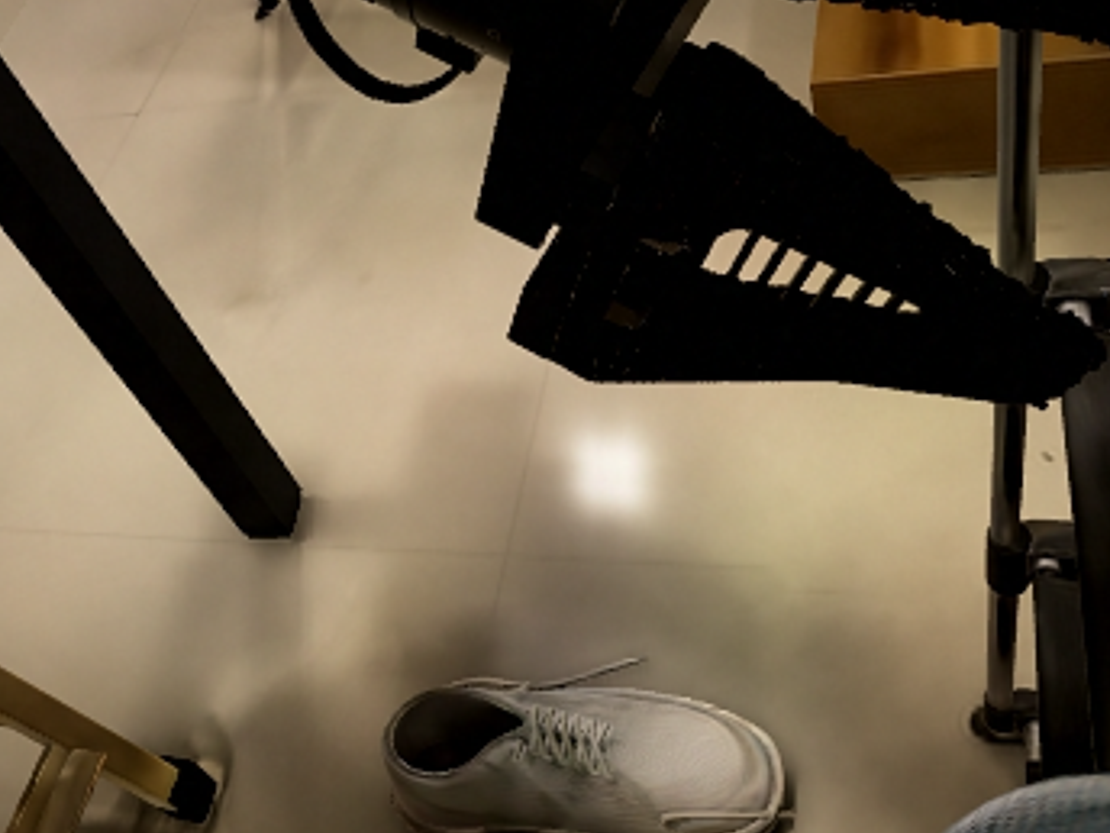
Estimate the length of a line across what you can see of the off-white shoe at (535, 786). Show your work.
Real size ≈ 23.5 cm
Opposite edges: (400, 816), (770, 736)
Size in pixels = √((770 − 400)² + (816 − 736)²) = 379 px
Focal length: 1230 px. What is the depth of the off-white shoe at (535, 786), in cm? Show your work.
Depth = focal length × real size / size in pixels = 1230 × 23.5 / 379 = 76.3 cm
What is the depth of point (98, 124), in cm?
150.7
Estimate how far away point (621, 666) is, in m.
0.82
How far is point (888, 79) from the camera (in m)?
0.95
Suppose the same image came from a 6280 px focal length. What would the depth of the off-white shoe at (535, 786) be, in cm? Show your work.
Depth = focal length × real size / size in pixels = 6280 × 23.5 / 379 = 389.4 cm
